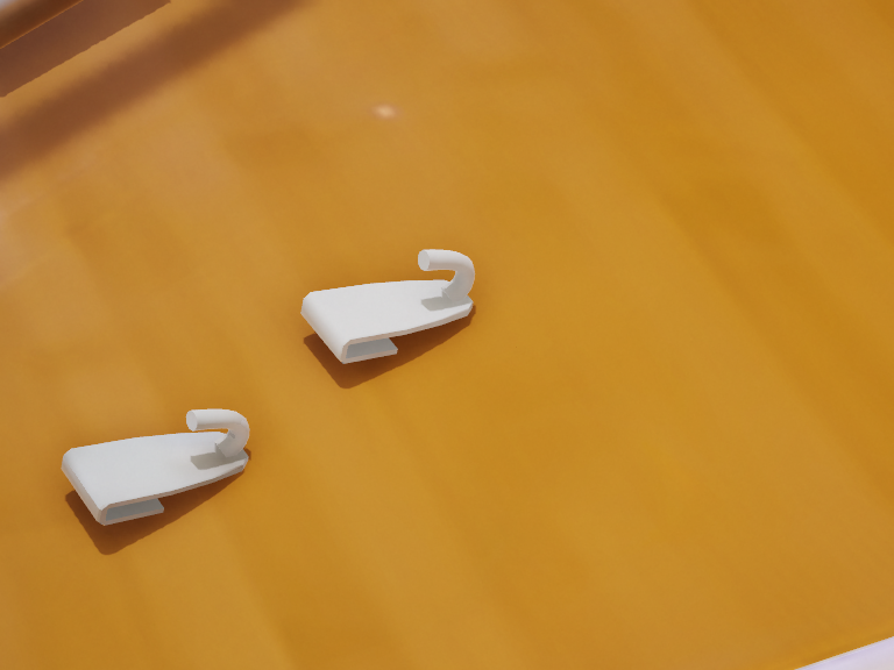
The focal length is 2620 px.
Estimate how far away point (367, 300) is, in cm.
54.8
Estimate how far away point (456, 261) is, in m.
0.549
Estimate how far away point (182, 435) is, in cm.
52.6
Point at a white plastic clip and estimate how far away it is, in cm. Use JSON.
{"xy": [370, 306], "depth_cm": 54.7}
